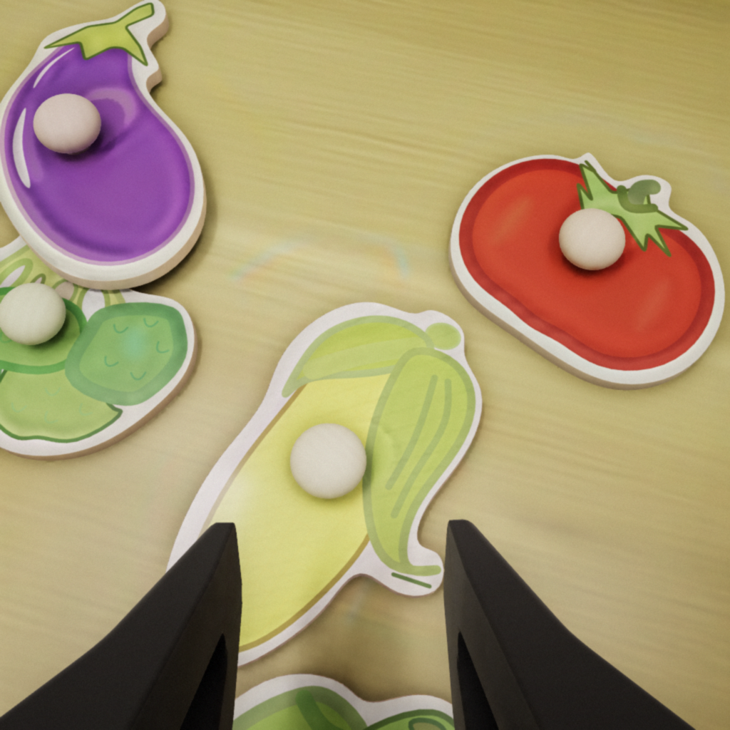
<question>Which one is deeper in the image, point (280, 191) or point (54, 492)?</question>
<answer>Probably point (280, 191).</answer>
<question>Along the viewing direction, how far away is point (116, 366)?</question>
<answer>Point (116, 366) sits about 16.6 centimeters away.</answer>
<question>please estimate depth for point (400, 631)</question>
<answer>Roughly 15.2 centimeters from the viewpoint.</answer>
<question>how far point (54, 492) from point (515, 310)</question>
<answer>Close to 10.0 centimeters.</answer>
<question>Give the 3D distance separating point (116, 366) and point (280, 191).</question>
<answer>Best guess: 5.4 centimeters.</answer>
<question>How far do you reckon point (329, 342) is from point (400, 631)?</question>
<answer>approx 5.8 centimeters</answer>
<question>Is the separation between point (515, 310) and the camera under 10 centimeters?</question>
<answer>no</answer>
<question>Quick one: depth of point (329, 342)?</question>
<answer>Point (329, 342) sits about 16.9 centimeters away.</answer>
